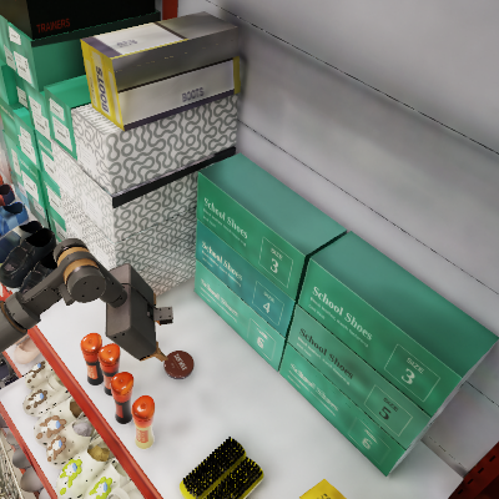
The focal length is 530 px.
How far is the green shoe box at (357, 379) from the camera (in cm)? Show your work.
Real size ≈ 31.1 cm
Endpoints: (290, 345), (435, 419)
Apparent size = sqrt((435 - 290)^2 + (419 - 345)^2) = 163 px
Depth = focal length * real size / apparent size = 530 * 31.1 / 163 = 101.1 cm
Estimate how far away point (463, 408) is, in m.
0.957
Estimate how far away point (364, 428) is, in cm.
100.9
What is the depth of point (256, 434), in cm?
106.3
